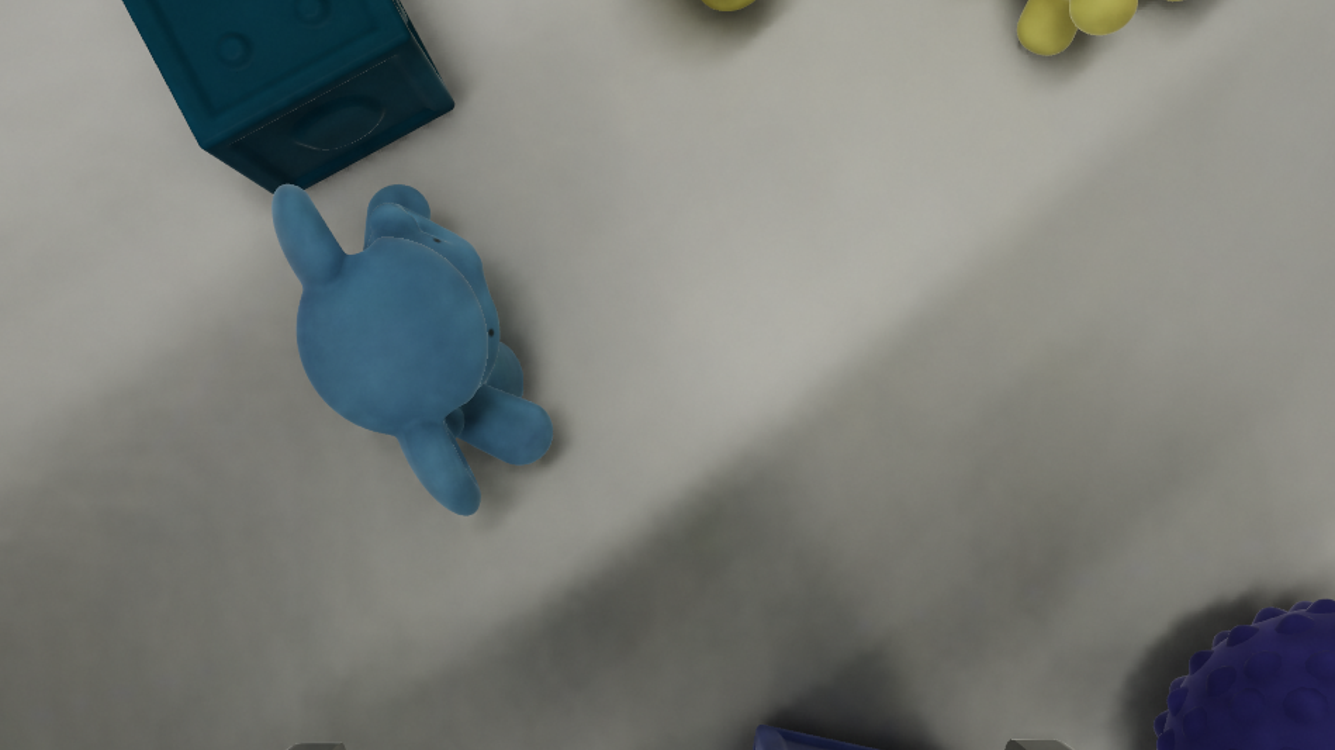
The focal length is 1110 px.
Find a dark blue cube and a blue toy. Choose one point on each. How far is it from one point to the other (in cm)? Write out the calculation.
Dark blue cube: at (269, 96), depth: about 24.8 cm
Blue toy: at (380, 337), depth: about 21.4 cm
Offset in the image plane: about 6.6 cm
Depth offset = 24.8 - 21.4 = 3.4 cm
Total distance = sqrt(offset in the image plane^2 + depth offset^2) = sqrt(6.6^2 + 3.4^2) = 7.4 cm
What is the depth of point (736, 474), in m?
0.298
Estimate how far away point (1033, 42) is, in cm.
29.1
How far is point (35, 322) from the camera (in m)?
0.303
